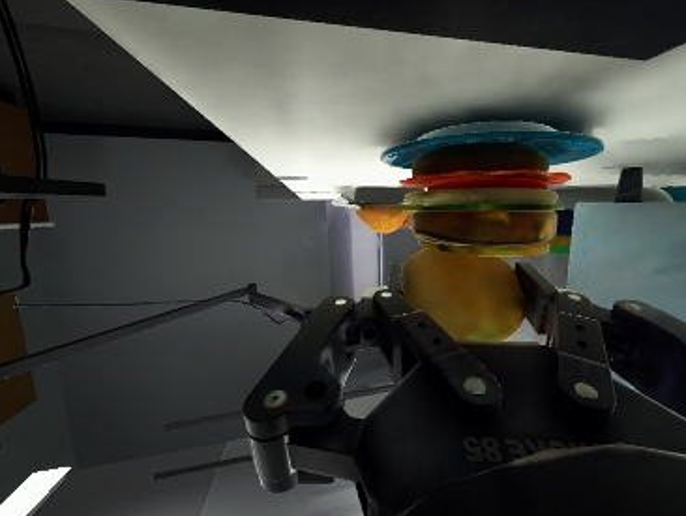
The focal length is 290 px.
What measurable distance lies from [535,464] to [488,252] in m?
0.086

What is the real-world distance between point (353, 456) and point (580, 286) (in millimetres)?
283

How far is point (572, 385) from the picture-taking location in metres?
0.060

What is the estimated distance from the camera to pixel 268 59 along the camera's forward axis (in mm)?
68

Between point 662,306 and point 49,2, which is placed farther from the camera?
point 49,2

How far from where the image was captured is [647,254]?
17.9 centimetres

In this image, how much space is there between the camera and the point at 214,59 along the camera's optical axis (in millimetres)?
70

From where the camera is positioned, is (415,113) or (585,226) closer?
(415,113)

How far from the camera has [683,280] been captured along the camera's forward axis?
0.523 feet

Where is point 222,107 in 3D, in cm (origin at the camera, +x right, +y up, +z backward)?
(-3.7, 5.1, -10.4)

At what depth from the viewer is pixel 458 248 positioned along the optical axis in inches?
4.46

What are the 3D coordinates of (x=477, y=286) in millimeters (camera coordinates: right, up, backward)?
(75, -15, -142)

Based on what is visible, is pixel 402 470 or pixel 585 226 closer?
pixel 402 470

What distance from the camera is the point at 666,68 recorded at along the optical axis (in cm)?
5.5

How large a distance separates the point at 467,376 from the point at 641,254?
23.6 cm

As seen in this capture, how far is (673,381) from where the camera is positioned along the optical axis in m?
0.073

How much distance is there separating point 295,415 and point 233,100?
0.093 metres
